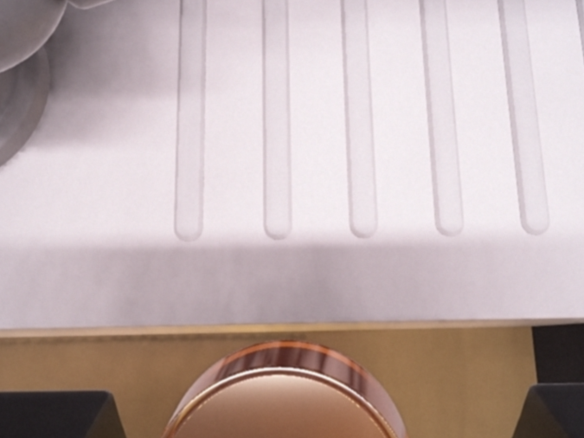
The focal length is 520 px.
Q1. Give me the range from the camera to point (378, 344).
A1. 200 millimetres.

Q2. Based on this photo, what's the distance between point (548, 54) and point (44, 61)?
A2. 118 millimetres.

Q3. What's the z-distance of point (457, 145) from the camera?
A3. 118 millimetres.

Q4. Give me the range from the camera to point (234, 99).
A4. 121 millimetres.

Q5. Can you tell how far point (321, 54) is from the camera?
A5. 123 millimetres.

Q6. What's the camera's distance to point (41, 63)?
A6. 118 millimetres.

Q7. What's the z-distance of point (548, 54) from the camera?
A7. 123 millimetres.

